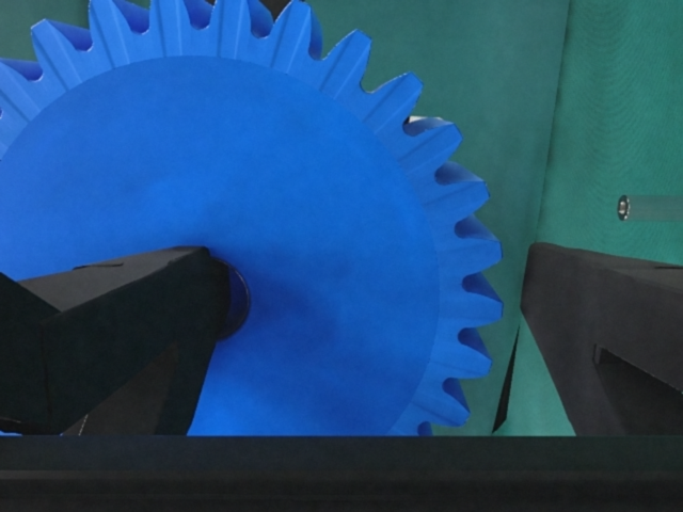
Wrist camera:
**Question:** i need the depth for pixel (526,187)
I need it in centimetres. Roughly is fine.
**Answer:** It's about 58 cm away.

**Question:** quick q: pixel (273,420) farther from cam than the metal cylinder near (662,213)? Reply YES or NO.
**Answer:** NO

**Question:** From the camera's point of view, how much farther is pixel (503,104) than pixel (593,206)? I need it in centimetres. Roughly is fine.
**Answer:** It's 10 cm deeper.

